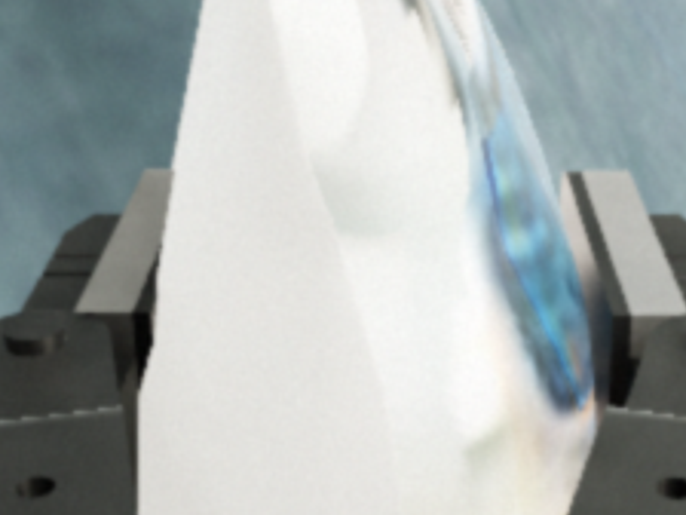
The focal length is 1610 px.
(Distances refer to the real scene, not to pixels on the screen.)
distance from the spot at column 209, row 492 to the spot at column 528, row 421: 2.7 cm
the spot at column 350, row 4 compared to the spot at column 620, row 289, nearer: the spot at column 350, row 4
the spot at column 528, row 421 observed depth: 13.3 cm
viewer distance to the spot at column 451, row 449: 12.6 cm
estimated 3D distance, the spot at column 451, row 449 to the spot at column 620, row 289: 2.4 cm
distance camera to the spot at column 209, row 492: 13.2 cm
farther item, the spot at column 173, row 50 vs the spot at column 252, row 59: the spot at column 173, row 50
